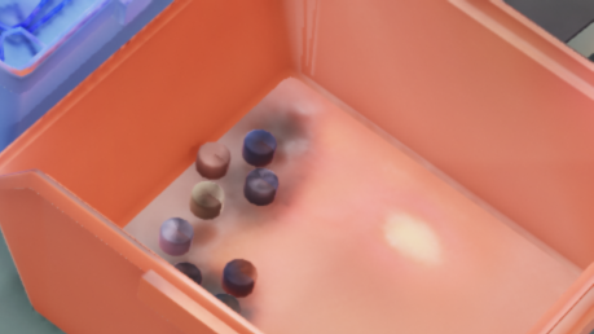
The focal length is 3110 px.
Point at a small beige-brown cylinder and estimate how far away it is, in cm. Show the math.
Pixel: (202, 194)
Edges: (203, 219), (210, 181)
Size in pixels = sqrt((210 - 203)^2 + (219 - 181)^2) = 39 px
Physical size ≈ 1.0 cm
Distance from the camera = focal length * physical size / size in pixels = 3110 * 1.0 / 39 = 79.7 cm
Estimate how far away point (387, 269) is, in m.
0.83
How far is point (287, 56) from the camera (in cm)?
85.9
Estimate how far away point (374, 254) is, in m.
0.83
